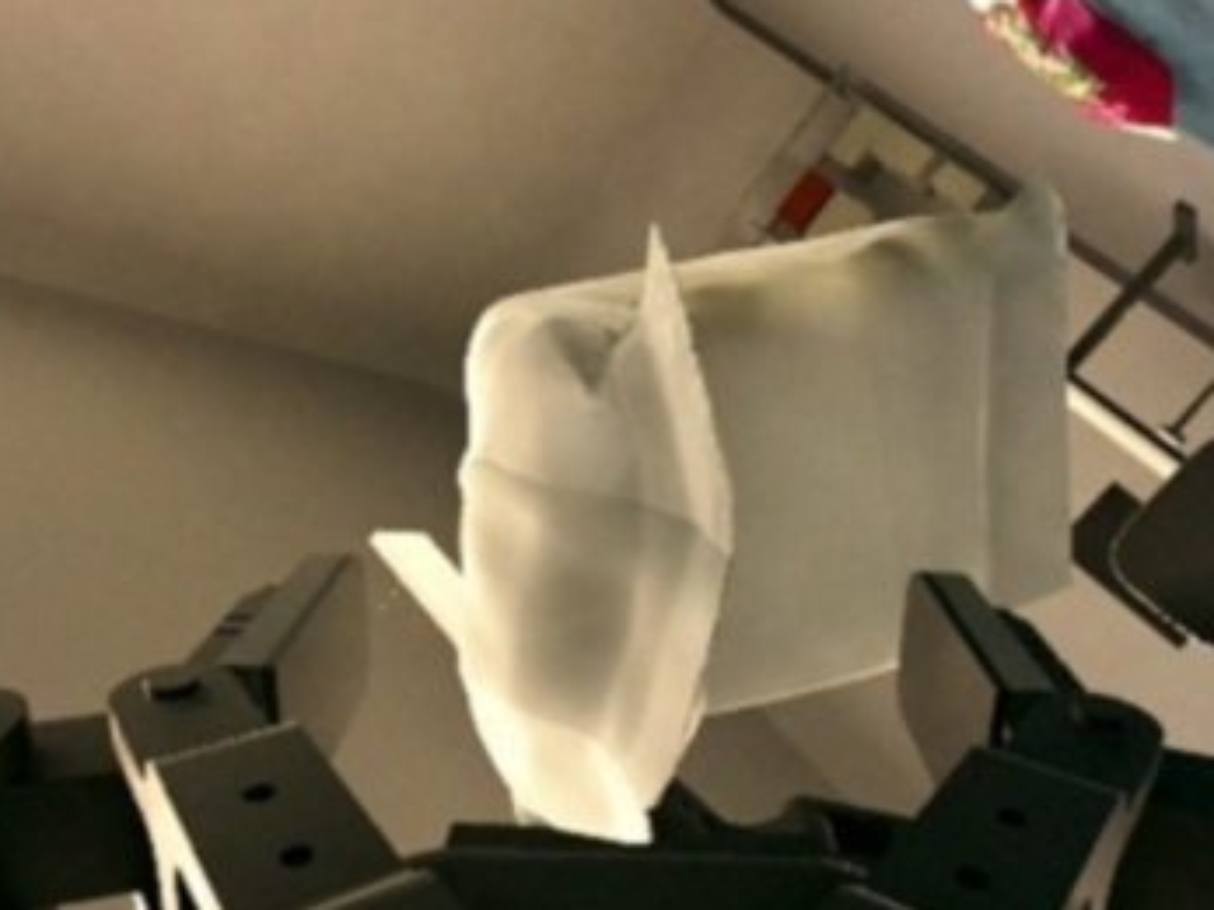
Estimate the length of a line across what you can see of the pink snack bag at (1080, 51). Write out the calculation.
True size ≈ 5.5 cm
Edges: (1052, 83), (1110, 18)
Size in pixels = √((1110 − 1052)² + (83 − 18)²) = 87 px
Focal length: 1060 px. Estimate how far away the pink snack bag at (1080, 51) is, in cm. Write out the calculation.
Distance = focal length × true size ÷ size in pixels = 1060 × 5.5 ÷ 87 = 67.0 cm
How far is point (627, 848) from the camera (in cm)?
8.7
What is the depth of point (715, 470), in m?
0.130
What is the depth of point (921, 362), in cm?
21.1
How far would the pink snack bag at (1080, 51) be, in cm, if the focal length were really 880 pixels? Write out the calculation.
Distance = focal length × true size ÷ size in pixels = 880 × 5.5 ÷ 87 = 55.6 cm
